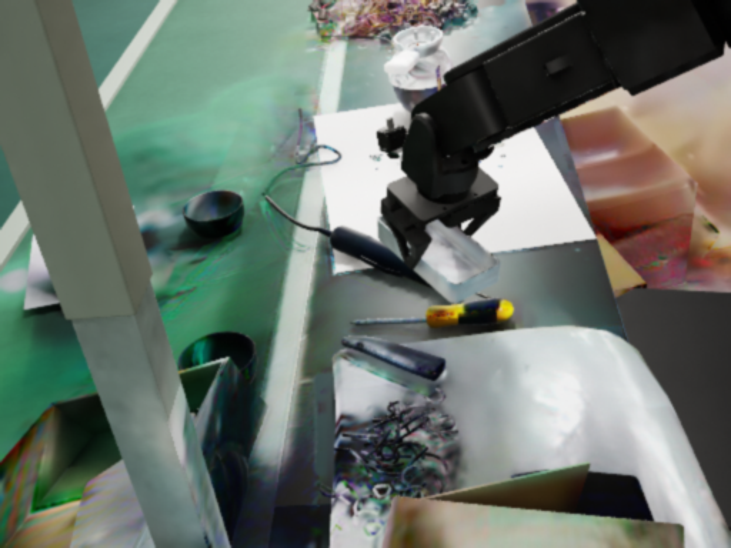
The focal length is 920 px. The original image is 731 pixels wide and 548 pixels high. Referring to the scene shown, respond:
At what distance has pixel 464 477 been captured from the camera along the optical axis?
2.743ft

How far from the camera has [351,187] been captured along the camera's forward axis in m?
1.370

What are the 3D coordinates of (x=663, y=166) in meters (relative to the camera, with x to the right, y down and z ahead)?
(0.745, -0.270, 2.307)

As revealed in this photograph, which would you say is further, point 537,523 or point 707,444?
point 707,444

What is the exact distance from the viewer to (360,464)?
86.4 cm

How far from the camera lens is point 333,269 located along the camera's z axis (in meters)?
1.200

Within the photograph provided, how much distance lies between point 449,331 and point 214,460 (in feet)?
1.081

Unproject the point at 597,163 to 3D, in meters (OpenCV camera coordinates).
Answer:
(0.620, -0.296, 2.464)

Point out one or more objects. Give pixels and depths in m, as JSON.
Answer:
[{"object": "black round ring", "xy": [229, 201], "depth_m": 1.362}, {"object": "white round plastic housing", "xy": [410, 46], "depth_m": 1.502}]

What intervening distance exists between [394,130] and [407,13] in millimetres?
902

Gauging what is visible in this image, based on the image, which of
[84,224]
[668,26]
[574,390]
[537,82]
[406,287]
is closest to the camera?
[84,224]

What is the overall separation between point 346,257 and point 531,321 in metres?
0.276

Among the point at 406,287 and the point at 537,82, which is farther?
the point at 406,287

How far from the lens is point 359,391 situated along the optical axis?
94.8 centimetres

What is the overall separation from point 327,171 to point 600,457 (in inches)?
28.34

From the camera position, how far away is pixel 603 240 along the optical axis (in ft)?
6.910

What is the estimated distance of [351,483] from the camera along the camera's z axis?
846 mm

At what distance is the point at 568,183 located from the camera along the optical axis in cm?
131.2
